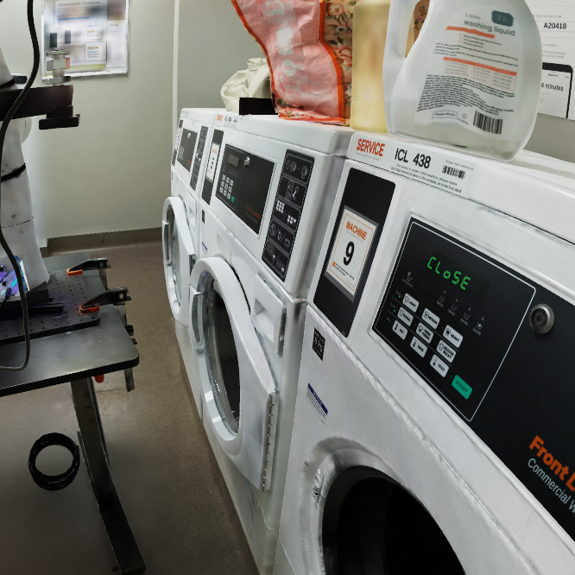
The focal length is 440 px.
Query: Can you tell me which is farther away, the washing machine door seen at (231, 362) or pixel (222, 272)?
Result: the washing machine door seen at (231, 362)
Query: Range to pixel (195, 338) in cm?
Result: 122.8 centimetres
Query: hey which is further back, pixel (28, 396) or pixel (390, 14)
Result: pixel (28, 396)
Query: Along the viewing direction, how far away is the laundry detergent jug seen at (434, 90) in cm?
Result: 43.2 centimetres
